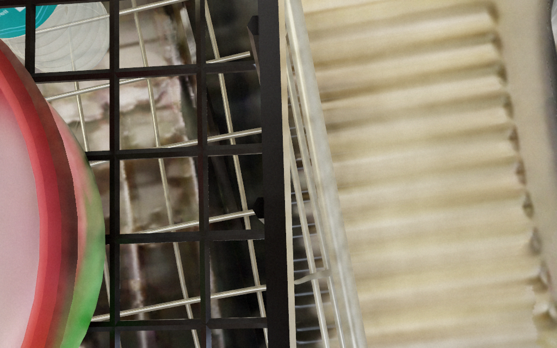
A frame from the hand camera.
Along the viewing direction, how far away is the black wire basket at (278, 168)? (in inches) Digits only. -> 2.6
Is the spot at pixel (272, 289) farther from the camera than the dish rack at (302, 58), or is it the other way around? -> dish rack at (302, 58)
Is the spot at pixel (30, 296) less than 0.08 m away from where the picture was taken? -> no
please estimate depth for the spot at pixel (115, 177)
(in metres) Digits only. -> 0.158
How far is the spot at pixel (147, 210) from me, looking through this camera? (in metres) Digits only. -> 0.440
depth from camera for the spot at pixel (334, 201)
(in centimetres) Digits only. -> 20.0
